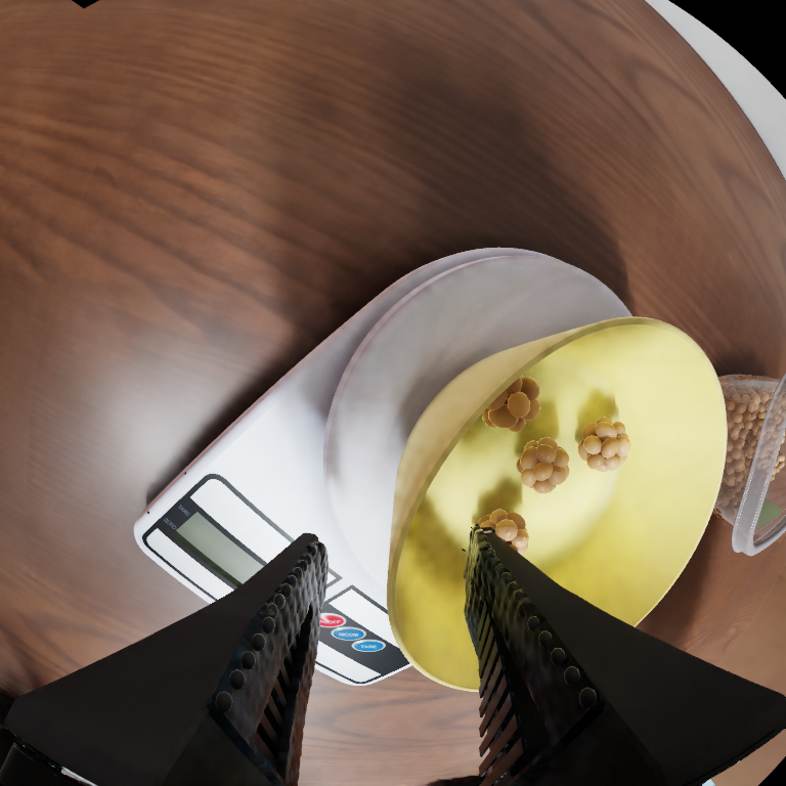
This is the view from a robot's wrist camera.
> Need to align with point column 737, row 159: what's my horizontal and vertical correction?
Right by 270 mm; up by 184 mm.
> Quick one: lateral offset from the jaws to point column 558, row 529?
Right by 66 mm.
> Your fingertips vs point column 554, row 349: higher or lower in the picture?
Lower.
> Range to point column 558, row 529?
About 139 mm.
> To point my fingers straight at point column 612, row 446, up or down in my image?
Up.
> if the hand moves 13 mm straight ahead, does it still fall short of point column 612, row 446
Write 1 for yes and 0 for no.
1
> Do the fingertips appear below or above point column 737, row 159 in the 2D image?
Below.
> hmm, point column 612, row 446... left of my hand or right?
Right.
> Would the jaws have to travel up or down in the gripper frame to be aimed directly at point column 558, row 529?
Down.
